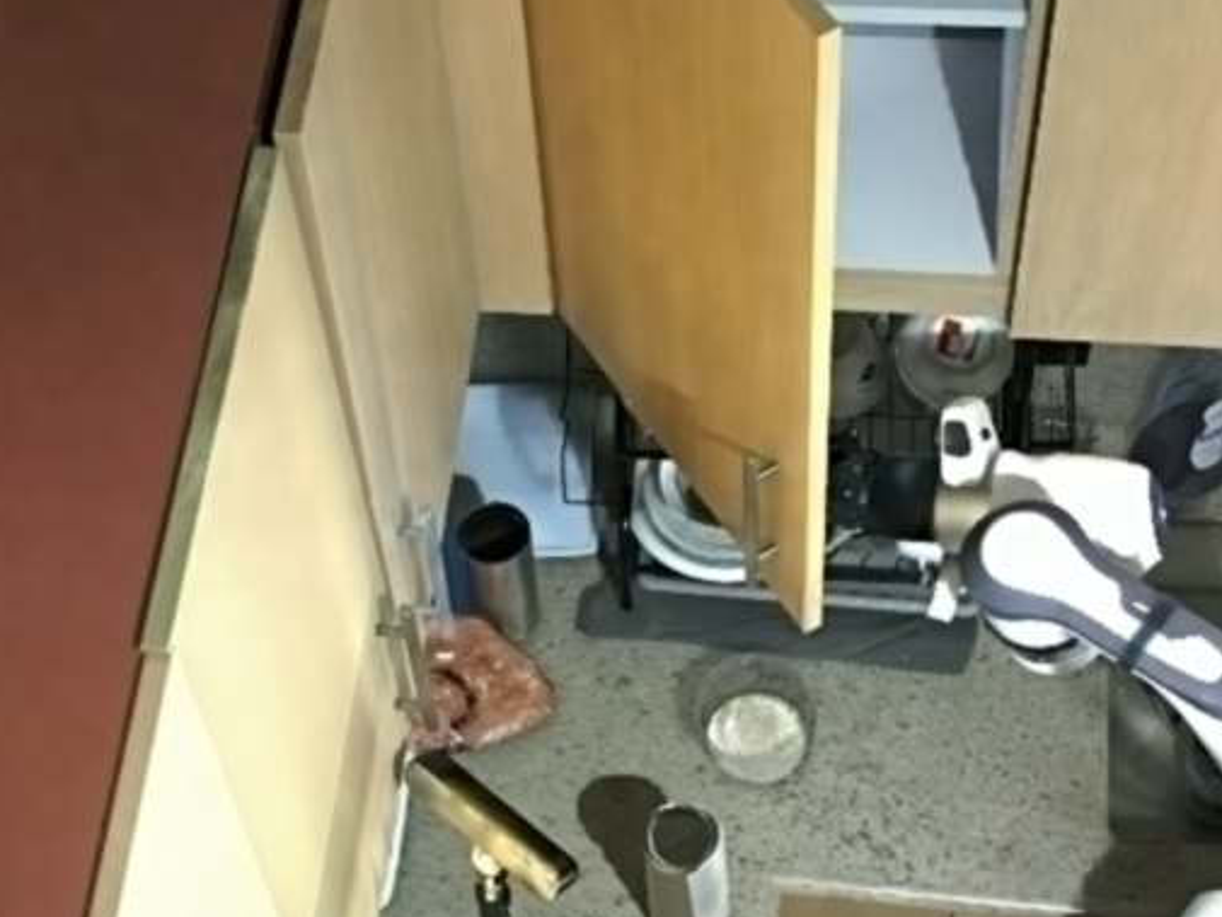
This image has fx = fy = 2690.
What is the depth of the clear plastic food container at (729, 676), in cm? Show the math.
Real span ≈ 14.1 cm
Opposite edges: (711, 668), (803, 759)
Span in the image = √((803 − 711)² + (759 − 668)²) = 129 px
Distance from the camera = focal length × real span ÷ span in the image = 2690 × 14.1 ÷ 129 = 294.0 cm
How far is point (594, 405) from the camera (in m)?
3.150
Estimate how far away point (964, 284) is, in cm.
244.2
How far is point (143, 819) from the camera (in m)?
1.471
